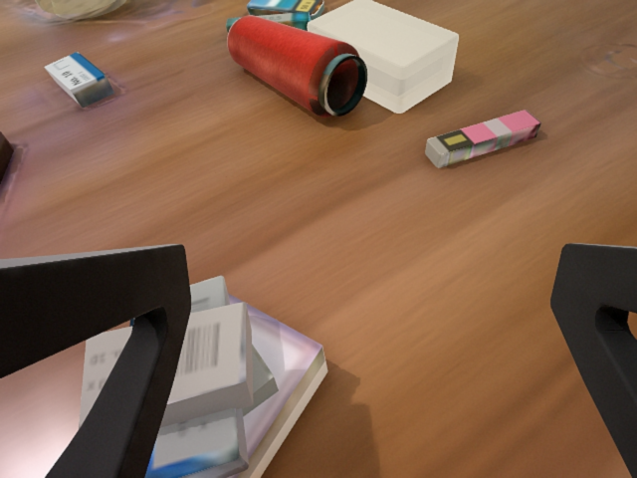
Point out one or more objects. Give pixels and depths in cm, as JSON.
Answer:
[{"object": "red cylinder", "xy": [324, 60], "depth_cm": 29.8}]

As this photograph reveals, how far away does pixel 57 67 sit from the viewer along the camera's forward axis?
372 millimetres

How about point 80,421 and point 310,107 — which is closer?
point 80,421

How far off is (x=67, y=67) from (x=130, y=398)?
0.38 m

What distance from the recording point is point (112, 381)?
0.07 meters

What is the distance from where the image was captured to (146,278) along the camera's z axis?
0.07 m

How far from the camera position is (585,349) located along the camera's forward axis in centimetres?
8.3

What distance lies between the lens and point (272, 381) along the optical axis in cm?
17.1

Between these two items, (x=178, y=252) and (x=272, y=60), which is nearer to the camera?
(x=178, y=252)

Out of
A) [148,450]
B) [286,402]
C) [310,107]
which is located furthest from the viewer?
[310,107]

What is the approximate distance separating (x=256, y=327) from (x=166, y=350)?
12.0 centimetres

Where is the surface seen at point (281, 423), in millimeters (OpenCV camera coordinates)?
(-15, 72, 180)

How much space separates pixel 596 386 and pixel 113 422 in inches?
3.11

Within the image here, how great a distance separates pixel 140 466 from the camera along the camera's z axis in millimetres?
70

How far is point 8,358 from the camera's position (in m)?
0.04

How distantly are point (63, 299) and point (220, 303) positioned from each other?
0.412ft

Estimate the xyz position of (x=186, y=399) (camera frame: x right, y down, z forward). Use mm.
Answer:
(-40, 49, 140)

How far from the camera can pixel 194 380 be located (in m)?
0.14
